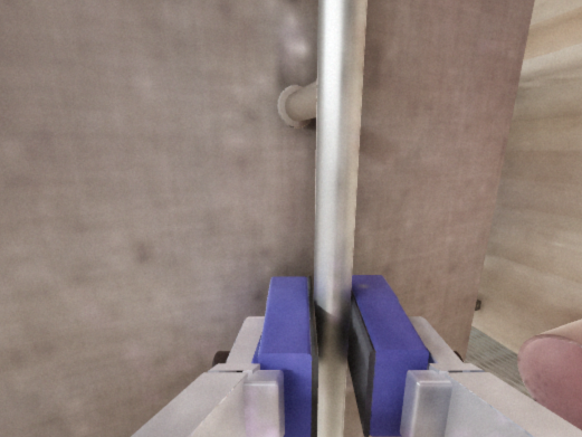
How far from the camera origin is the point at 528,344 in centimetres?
24.1

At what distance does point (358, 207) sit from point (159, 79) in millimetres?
67

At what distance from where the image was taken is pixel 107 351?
0.076 meters

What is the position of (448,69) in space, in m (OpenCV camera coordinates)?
(0.055, -0.051, 0.095)

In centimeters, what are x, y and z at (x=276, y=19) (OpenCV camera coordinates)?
(-0.3, -5.1, 7.2)

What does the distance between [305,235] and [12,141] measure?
72 millimetres

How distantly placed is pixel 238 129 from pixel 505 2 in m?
0.107

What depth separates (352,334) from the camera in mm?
65

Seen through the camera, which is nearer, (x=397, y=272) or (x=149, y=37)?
(x=149, y=37)

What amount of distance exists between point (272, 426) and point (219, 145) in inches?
2.50

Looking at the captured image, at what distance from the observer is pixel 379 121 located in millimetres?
90

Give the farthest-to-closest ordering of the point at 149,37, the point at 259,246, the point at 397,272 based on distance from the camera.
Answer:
1. the point at 397,272
2. the point at 259,246
3. the point at 149,37

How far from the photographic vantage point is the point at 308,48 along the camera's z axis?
77 millimetres

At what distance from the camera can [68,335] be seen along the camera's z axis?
7.1 cm

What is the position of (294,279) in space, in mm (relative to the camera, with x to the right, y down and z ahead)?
(1, 18, 78)

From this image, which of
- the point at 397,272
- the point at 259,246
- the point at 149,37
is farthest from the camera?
the point at 397,272

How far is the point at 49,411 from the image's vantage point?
7.4 centimetres

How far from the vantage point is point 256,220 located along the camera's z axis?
8.2 centimetres

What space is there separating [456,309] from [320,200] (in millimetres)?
110

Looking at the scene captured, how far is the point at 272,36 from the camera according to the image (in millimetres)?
73

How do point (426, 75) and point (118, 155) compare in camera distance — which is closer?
point (118, 155)

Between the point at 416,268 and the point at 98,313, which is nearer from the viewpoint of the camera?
the point at 98,313

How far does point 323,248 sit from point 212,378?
0.033 metres
